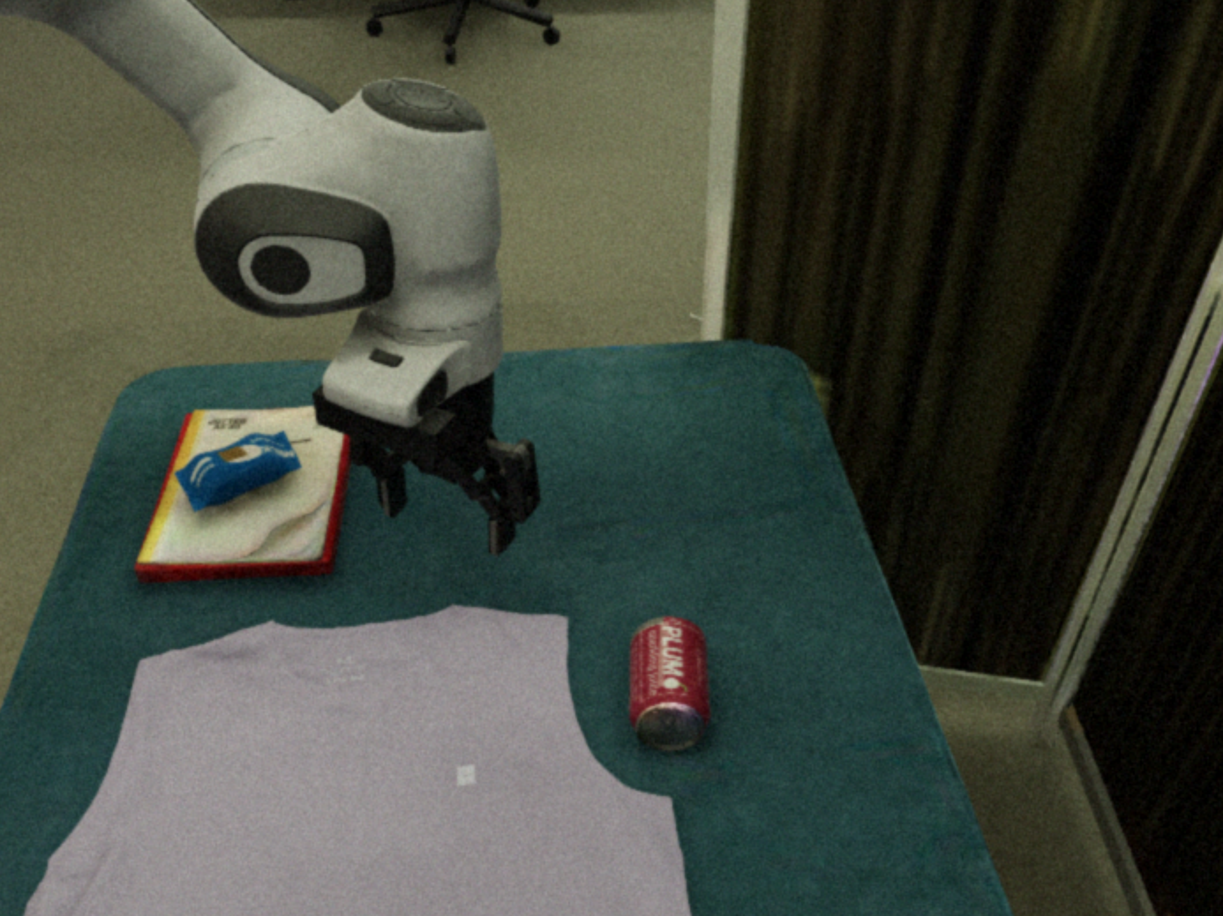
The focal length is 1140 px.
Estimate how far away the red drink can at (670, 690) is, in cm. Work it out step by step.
Physical size ≈ 10.2 cm
Edges: (670, 616), (670, 751)
Size in the image = 751 - 616 = 135 px
Distance = focal length · physical size / size in the image = 1140 · 10.2 / 135 = 86.1 cm
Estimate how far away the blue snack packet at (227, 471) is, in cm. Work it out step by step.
Physical size ≈ 10.2 cm
Edges: (184, 490), (290, 444)
Size in the image = √((290 - 184)² + (490 - 444)²) = 116 px
Distance = focal length · physical size / size in the image = 1140 · 10.2 / 116 = 100.2 cm
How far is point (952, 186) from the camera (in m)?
1.214
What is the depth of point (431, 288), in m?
0.698
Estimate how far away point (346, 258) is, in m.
0.656
